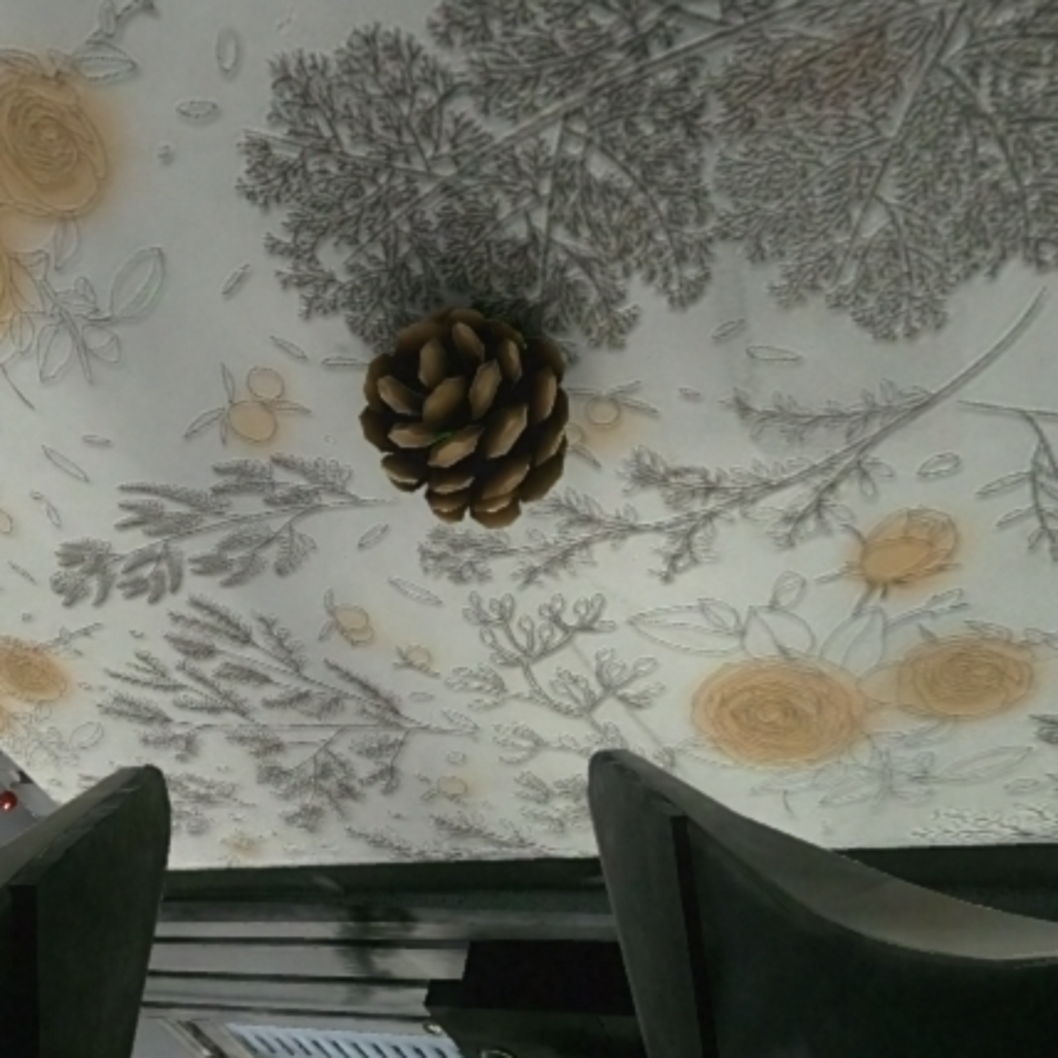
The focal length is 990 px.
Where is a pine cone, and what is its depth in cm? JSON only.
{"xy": [490, 384], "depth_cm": 16.6}
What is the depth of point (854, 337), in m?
0.174
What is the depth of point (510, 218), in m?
0.175
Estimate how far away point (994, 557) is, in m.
0.196
